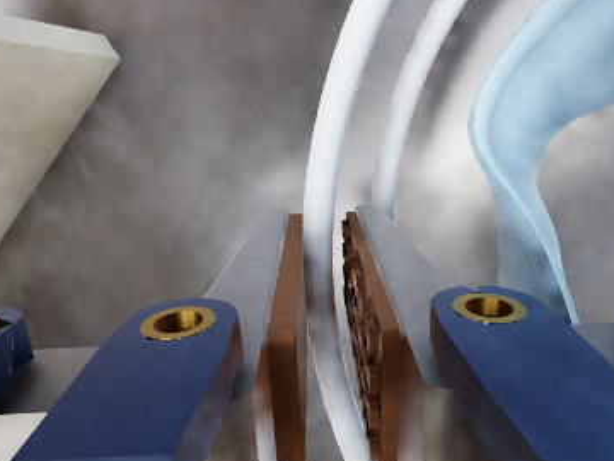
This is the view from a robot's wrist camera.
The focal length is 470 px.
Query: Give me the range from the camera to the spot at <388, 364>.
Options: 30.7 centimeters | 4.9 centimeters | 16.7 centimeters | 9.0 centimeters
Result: 4.9 centimeters
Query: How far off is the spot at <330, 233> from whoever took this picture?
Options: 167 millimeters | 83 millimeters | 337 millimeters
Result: 83 millimeters
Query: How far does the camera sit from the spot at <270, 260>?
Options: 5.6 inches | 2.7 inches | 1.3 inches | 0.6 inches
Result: 2.7 inches
